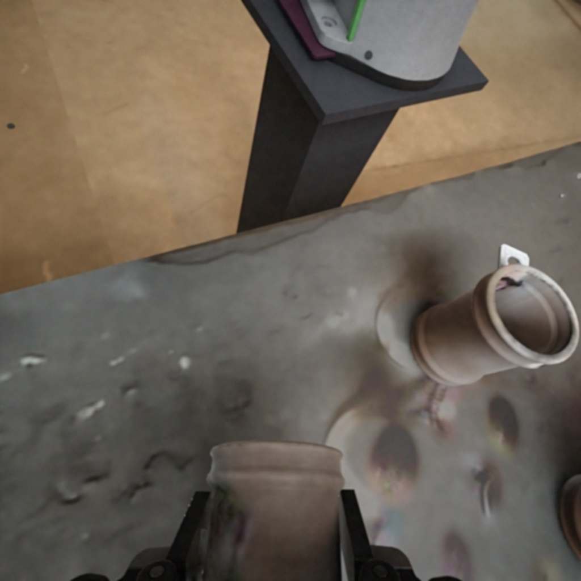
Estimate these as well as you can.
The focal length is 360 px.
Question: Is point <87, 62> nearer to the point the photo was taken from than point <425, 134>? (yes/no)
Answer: Yes.

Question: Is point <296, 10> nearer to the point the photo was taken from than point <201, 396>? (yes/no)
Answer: No.

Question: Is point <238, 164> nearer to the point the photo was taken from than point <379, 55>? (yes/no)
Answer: No.

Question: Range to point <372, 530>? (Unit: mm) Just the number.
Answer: 204

